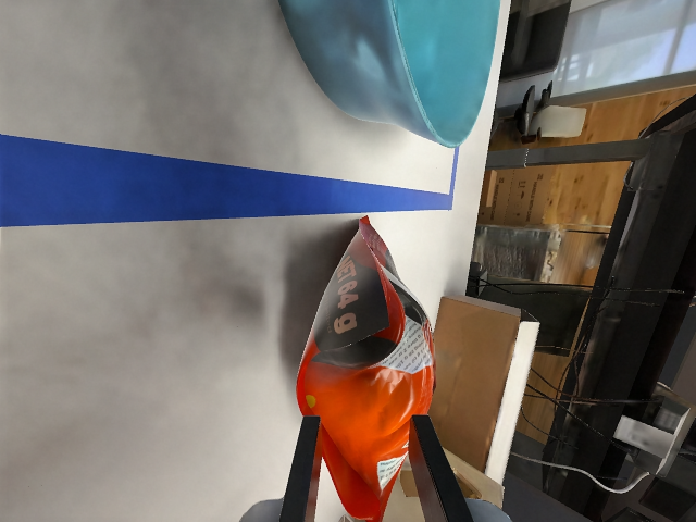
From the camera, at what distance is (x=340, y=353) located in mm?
99

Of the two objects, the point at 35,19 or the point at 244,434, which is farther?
the point at 244,434

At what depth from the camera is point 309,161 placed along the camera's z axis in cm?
14.0

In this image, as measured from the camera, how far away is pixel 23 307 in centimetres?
6.8

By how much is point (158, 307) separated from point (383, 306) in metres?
0.090

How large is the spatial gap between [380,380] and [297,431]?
0.104m

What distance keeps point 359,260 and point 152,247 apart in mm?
92

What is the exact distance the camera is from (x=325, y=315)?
0.117m

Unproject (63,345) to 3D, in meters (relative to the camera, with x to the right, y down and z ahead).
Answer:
(-0.092, 0.027, 0.075)

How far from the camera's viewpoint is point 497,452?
14.17 inches

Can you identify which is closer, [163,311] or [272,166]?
[163,311]

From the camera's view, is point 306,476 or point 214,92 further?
point 214,92

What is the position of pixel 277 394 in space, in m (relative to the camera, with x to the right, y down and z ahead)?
(-0.046, 0.088, 0.153)

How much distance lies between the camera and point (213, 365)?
0.115 metres

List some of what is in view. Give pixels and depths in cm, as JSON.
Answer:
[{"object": "red snack bag", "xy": [370, 358], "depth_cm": 9.0}]

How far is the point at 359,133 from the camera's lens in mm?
172

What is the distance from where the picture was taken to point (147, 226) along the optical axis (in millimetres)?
86

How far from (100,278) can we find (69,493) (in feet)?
0.254
